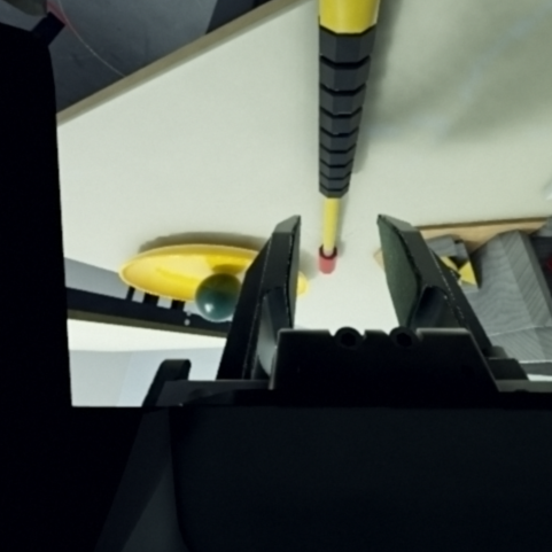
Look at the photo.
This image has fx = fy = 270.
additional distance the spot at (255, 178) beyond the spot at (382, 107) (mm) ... 61
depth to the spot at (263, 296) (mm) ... 78
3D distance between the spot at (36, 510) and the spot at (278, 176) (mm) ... 161
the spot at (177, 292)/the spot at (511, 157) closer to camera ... spot at (511, 157)
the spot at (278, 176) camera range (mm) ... 158
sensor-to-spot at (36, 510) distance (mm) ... 19
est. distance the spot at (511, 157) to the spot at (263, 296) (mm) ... 162
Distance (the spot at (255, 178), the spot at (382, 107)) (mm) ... 87
